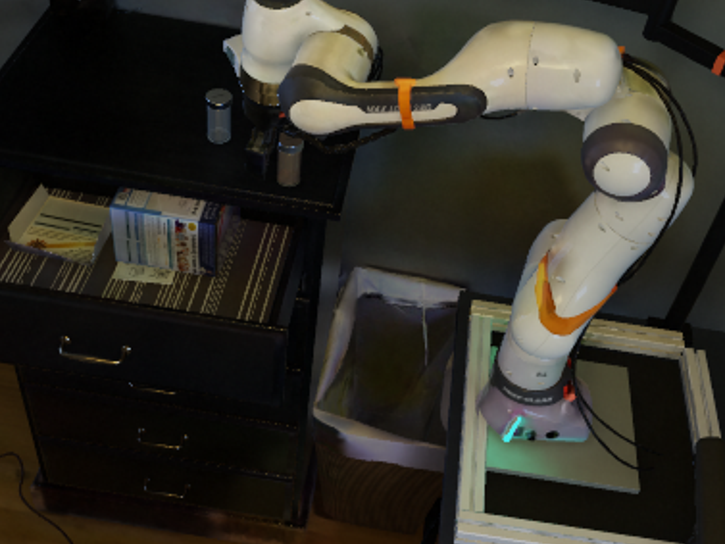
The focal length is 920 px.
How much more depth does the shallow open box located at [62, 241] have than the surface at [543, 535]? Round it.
roughly 0.2 m
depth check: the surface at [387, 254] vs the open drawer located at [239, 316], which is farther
the surface at [387, 254]
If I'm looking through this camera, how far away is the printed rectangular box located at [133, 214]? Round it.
roughly 1.6 m
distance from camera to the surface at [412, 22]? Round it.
roughly 1.8 m
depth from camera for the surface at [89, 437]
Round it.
roughly 2.2 m
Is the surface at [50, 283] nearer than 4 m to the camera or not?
yep
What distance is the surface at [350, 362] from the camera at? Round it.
roughly 2.5 m
